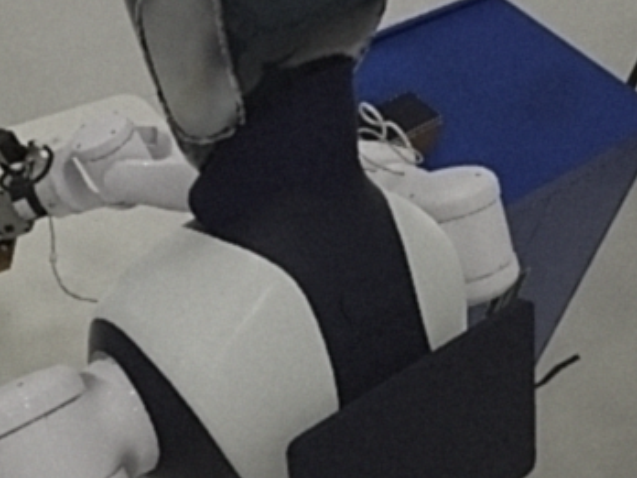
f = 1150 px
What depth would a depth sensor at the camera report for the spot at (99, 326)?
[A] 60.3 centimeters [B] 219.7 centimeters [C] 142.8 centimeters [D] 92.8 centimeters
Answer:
D
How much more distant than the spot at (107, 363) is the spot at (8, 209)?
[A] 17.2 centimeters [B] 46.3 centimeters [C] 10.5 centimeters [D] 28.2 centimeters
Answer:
B
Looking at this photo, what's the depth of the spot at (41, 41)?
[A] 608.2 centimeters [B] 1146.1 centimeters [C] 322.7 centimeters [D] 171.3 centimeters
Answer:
C
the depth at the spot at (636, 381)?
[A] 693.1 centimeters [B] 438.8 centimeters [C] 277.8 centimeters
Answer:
C
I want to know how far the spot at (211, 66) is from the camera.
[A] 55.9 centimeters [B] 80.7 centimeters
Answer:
B
